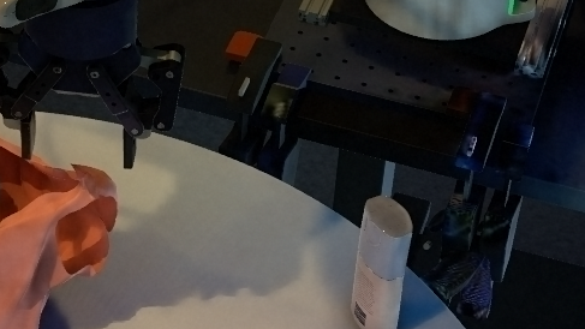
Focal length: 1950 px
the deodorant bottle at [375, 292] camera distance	152 cm
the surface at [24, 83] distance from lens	136 cm
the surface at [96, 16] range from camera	125 cm
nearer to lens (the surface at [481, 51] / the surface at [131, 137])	the surface at [131, 137]
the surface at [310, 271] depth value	161 cm
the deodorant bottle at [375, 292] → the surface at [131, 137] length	27 cm
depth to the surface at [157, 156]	169 cm
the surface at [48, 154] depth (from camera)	169 cm
